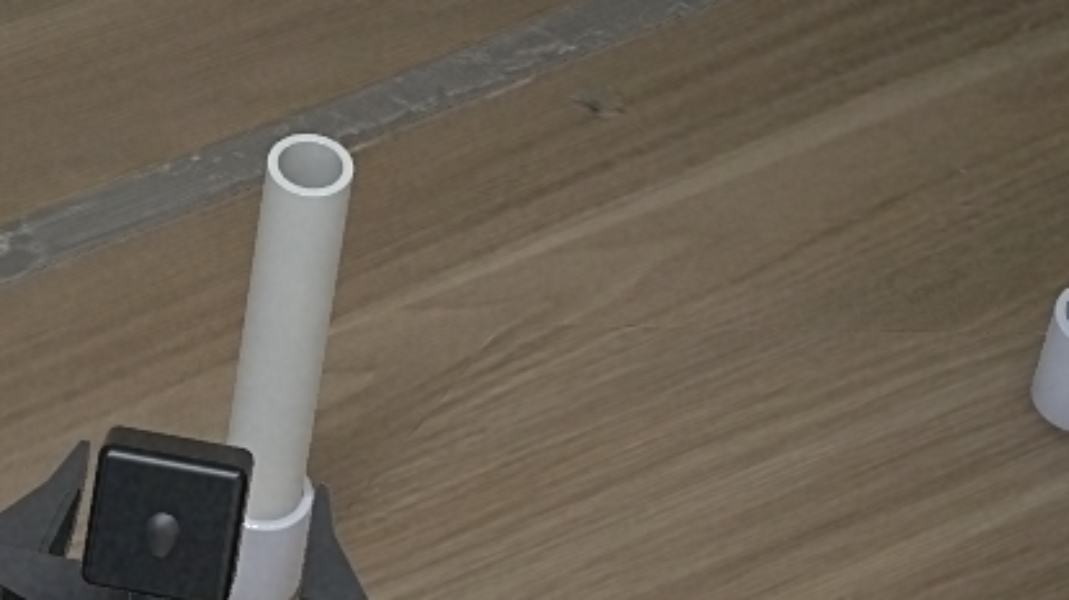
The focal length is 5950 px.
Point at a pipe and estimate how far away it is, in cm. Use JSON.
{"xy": [305, 243], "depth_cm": 178.8}
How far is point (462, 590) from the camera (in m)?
1.93
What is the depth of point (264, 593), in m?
1.91
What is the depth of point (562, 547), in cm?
194.6
